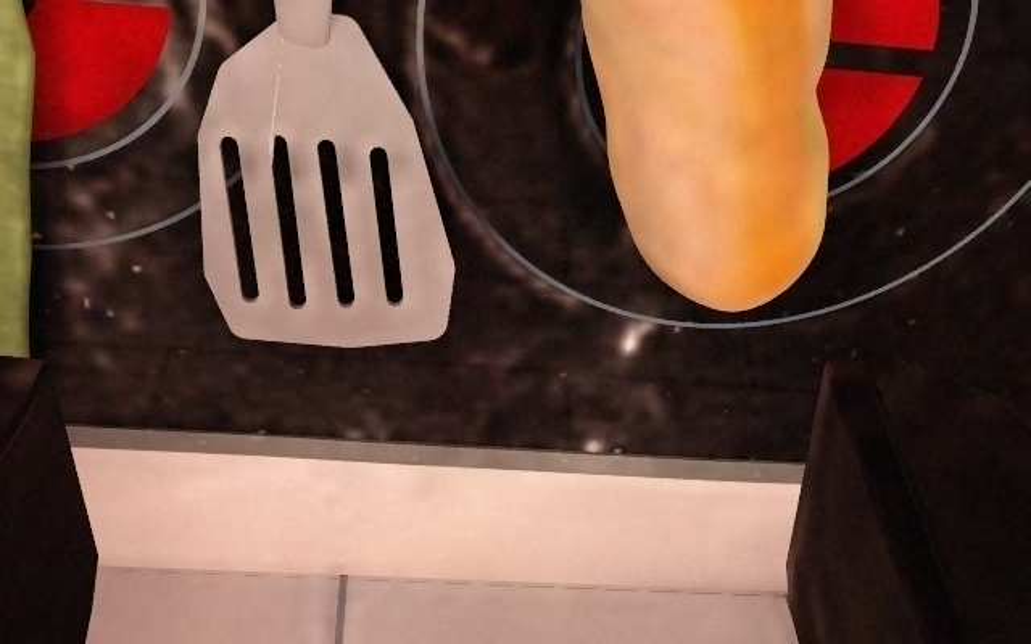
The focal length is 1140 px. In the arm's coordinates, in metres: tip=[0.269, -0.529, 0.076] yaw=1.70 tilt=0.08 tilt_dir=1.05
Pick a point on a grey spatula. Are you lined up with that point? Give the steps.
Grey spatula: at (356, 110)
Where the gripper would land: above the picture
Offset right in the picture ≈ -0.012 m
Offset up in the picture ≈ -0.017 m
Picture right, in the arm's axes = (cos(yaw), sin(yaw)) = (cos(1.70), sin(1.70)) = (-0.129, 0.992)
Picture up, in the arm's axes = (-sin(yaw), cos(yaw)) = (-0.992, -0.129)
Move = offset right × picture right + offset up × picture up = -0.012 × (-0.129, 0.992) + (-0.017) × (-0.992, -0.129) = (0.018, -0.010) m
Goal = tip + move = (0.269, -0.529) + (0.018, -0.010) = (0.287, -0.539) m
Distance to move = √(0.018² + (-0.010)²) = 0.021 m
Lined up (within 0.02 m)? 0.021 ≥ 0.02, so no
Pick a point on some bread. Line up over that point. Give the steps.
Bread: at (727, 226)
Where the gripper would land: above the picture
Offset right in the picture ≈ 0.039 m
Offset up in the picture ≈ -0.025 m
Picture right, in the arm's axes = (cos(yaw), sin(yaw)) = (cos(1.70), sin(1.70)) = (-0.129, 0.992)
Picture up, in the arm's axes = (-sin(yaw), cos(yaw)) = (-0.992, -0.129)
Move = offset right × picture right + offset up × picture up = 0.039 × (-0.129, 0.992) + (-0.025) × (-0.992, -0.129) = (0.020, 0.042) m
Goal = tip + move = (0.269, -0.529) + (0.020, 0.042) = (0.289, -0.487) m
Distance to move = √(0.020² + 0.042²) = 0.047 m
Lined up already (within 0.02 m)? 0.047 ≥ 0.02, so no
